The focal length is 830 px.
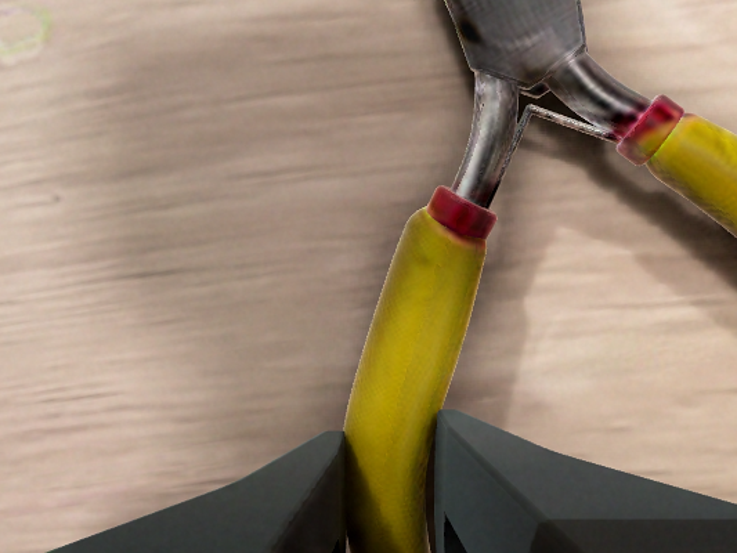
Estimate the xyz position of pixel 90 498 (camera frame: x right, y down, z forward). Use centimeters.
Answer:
(-4.2, 3.3, 12.6)

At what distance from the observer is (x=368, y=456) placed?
3.84 inches

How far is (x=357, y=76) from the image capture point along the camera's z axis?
113 mm

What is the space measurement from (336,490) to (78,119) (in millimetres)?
68

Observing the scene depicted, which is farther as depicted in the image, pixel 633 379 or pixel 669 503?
pixel 633 379

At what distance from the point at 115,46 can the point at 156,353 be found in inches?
1.73

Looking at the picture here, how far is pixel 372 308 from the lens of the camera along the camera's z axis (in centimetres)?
11.6

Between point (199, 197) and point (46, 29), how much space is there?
0.106 ft

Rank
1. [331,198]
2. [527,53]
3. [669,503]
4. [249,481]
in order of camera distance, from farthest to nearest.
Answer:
1. [331,198]
2. [527,53]
3. [249,481]
4. [669,503]

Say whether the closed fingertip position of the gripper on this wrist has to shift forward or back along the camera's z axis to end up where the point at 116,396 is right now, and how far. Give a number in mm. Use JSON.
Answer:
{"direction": "forward", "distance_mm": 19}

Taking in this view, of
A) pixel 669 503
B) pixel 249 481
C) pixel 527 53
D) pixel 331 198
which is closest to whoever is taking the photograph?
pixel 669 503

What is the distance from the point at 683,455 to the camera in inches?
4.40

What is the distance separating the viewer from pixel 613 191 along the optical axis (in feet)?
0.36

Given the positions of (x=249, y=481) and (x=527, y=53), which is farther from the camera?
(x=527, y=53)

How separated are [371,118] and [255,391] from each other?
0.139ft

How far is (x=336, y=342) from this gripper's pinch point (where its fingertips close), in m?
0.02

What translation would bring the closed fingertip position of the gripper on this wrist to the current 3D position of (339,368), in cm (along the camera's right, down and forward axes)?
(-0.7, -1.1, 1.4)

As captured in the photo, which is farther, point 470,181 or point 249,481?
point 470,181

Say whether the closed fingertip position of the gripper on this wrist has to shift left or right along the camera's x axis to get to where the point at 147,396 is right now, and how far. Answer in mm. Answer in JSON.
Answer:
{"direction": "left", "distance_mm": 35}

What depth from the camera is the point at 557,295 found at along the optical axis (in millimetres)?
112

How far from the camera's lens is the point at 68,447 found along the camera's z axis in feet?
0.41

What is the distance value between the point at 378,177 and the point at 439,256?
22 millimetres

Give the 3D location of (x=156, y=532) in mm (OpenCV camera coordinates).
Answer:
(-13, 16, 53)

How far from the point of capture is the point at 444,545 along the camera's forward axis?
9.0 centimetres

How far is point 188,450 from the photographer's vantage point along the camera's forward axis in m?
0.12

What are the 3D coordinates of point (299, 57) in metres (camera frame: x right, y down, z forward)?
(-0.009, -0.030, 0.113)

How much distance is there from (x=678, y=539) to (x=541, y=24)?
0.221 ft
